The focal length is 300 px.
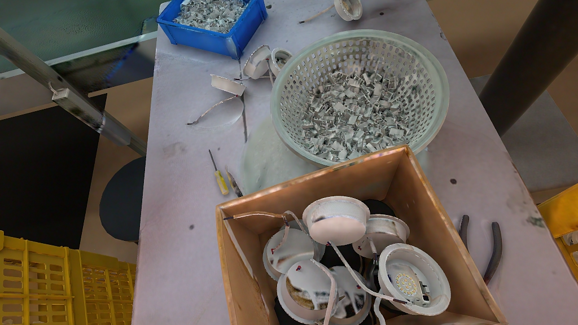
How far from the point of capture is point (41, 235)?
152.3 centimetres

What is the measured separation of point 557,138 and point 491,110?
338mm

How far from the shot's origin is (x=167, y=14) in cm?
66.2

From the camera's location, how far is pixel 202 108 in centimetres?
60.1

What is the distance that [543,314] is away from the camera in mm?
365

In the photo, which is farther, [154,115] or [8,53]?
[8,53]

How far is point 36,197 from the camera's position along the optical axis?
64.39 inches

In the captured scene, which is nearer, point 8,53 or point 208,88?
point 208,88

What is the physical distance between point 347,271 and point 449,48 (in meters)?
0.459

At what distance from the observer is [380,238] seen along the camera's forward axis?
33.6 cm

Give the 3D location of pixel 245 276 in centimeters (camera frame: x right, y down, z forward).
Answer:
(-5.0, 13.0, 34.0)

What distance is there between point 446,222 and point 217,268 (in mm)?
330

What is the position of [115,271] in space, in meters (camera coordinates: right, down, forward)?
(-0.655, 0.412, 1.129)

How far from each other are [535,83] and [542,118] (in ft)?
1.346

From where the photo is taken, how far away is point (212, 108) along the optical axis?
1.956 ft

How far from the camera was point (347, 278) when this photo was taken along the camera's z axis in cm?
36.5

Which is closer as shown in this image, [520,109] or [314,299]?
[314,299]
